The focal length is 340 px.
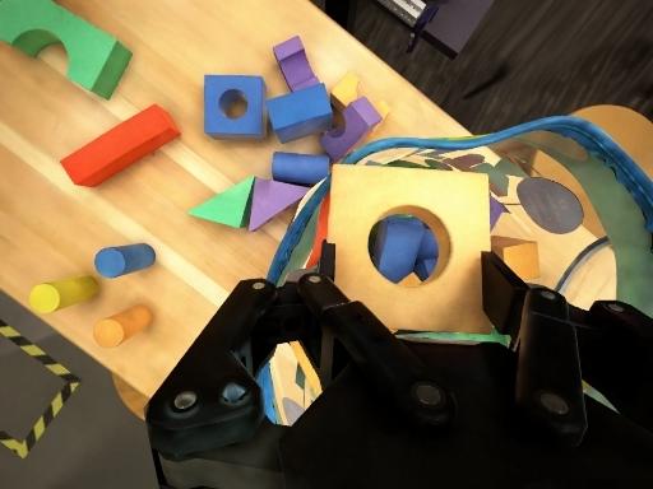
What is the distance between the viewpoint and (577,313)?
11.4 centimetres

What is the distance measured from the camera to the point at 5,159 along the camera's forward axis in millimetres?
480

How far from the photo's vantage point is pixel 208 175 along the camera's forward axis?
481 mm

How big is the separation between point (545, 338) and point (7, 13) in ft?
2.173

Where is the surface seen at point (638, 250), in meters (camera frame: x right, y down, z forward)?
(0.222, 0.004, 0.240)

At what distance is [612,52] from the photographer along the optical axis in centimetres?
146.8

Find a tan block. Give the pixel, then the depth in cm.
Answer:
(466,194), 15.6 cm

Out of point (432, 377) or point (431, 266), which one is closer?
point (432, 377)

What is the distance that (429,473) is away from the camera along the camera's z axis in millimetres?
60

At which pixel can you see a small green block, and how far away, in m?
[232, 208], 0.447 m

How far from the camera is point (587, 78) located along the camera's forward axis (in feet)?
4.837

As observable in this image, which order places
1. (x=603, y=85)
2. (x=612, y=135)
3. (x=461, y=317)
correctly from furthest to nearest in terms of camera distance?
(x=603, y=85), (x=612, y=135), (x=461, y=317)

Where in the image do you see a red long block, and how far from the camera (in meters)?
(140,130), 0.440 meters

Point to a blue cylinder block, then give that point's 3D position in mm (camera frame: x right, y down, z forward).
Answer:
(308, 173), at (-25, -94, 446)

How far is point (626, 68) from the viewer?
1.471 m

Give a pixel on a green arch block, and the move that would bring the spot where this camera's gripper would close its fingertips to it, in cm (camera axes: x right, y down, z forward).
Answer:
[89, 51], offset (-34.3, -25.5, 26.7)

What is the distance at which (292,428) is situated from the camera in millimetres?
70

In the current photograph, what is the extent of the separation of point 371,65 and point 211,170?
27.0 centimetres

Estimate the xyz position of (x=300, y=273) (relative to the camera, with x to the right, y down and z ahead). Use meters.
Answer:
(-0.010, 0.011, 0.131)

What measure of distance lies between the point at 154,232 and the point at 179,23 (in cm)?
29.4

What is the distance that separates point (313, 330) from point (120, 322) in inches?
15.86

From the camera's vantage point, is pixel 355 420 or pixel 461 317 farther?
pixel 461 317
